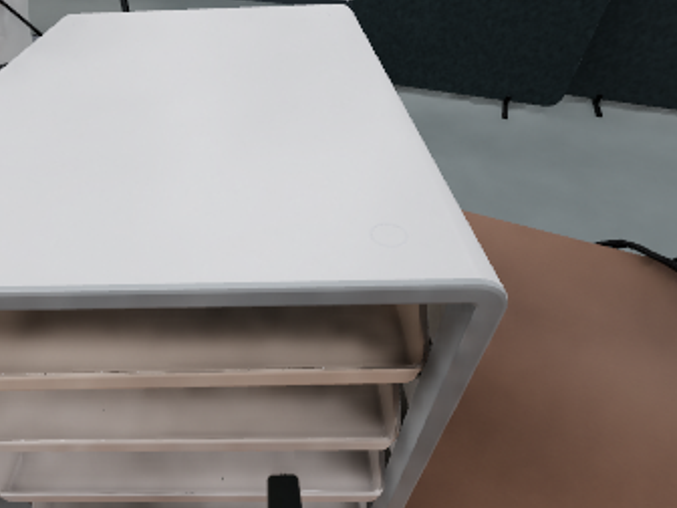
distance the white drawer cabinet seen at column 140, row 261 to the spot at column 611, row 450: 46.4 cm
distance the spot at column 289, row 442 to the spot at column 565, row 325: 41.4 cm
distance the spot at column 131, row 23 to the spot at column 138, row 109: 17.5 cm
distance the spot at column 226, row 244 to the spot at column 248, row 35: 24.6 cm
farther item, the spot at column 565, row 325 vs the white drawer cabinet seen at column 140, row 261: the spot at column 565, row 325
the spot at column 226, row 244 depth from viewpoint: 16.3 cm
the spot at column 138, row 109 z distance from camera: 24.1 cm
